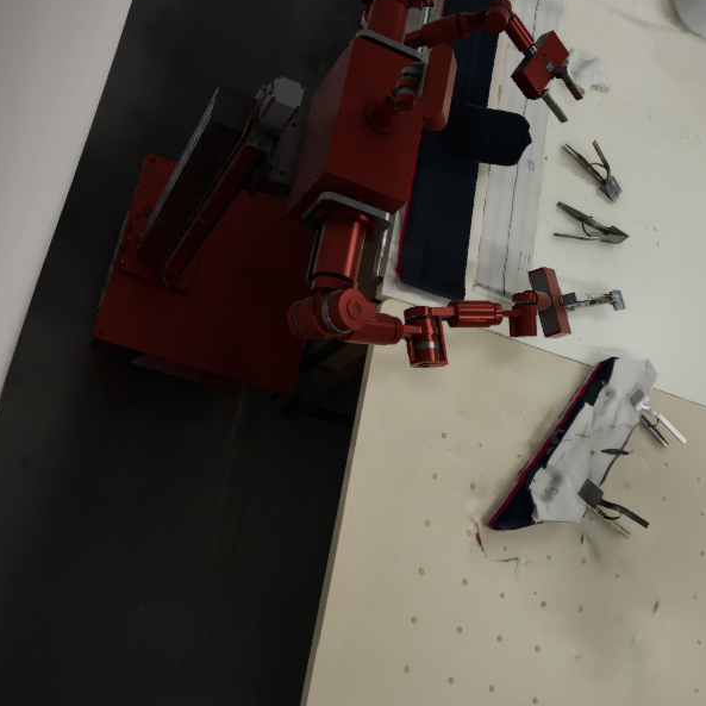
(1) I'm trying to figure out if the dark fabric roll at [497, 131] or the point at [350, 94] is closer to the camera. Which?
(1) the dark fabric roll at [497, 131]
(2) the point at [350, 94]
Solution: (2) the point at [350, 94]
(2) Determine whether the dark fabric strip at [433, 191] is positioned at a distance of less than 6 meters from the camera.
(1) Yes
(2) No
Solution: (1) Yes
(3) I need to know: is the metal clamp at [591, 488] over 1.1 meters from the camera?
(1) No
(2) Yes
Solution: (2) Yes
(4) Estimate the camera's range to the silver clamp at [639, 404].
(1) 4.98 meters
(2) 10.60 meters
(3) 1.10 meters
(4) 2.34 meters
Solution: (4) 2.34 meters
